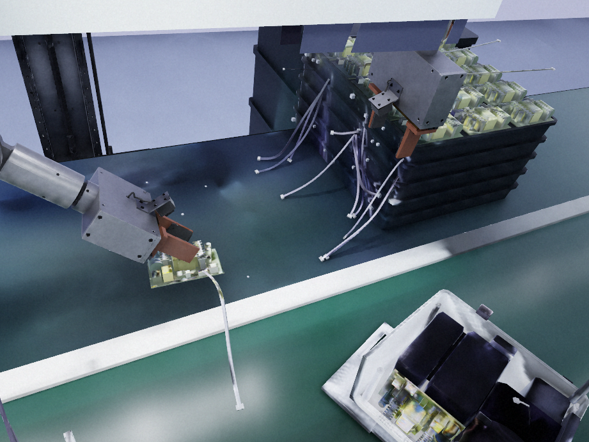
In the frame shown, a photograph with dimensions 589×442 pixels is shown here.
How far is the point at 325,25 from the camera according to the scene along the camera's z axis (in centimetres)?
40.7

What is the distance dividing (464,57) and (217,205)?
627 mm

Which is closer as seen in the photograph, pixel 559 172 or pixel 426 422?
pixel 426 422

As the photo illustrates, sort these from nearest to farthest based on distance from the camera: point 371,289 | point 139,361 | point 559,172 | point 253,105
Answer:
point 139,361, point 371,289, point 559,172, point 253,105

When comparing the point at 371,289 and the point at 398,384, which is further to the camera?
the point at 371,289

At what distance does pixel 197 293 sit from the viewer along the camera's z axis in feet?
2.461

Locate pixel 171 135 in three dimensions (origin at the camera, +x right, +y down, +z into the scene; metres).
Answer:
(-0.585, -0.409, 2.252)

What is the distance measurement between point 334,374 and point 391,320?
5.92 inches

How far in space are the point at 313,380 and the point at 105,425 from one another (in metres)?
0.276

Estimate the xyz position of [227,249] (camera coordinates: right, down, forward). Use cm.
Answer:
(-11.7, 4.9, 82.6)

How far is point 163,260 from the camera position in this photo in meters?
0.689

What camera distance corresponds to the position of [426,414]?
59.4 centimetres

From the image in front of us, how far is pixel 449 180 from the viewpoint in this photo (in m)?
0.895

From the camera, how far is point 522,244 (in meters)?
0.951

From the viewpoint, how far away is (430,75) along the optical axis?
0.608m

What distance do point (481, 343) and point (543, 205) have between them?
567 millimetres

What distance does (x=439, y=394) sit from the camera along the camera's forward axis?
57.6 centimetres
